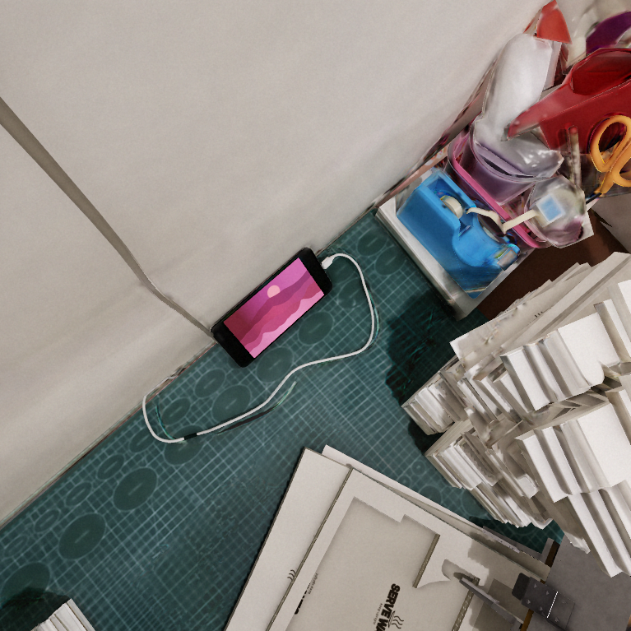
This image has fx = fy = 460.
Input: Depth estimate for the white charging cable @ [329, 262], please. [centimeters] Use a full sentence.
Output: From where the picture was taken, the white charging cable @ [329, 262] is about 61.8 cm away.
Input: What's the distance to the piled box blanks @ [587, 429] from the camera position in centimeters? Use a full sentence.
Output: The piled box blanks @ [587, 429] has a depth from the camera of 33.7 cm.
Input: Checking: how far is the blue tape dispenser @ [439, 200] from the point at [206, 123] in centimeters? Use a full sentence.
Output: Measured in 3D, the distance from the blue tape dispenser @ [439, 200] to the point at [206, 123] is 38.8 cm.
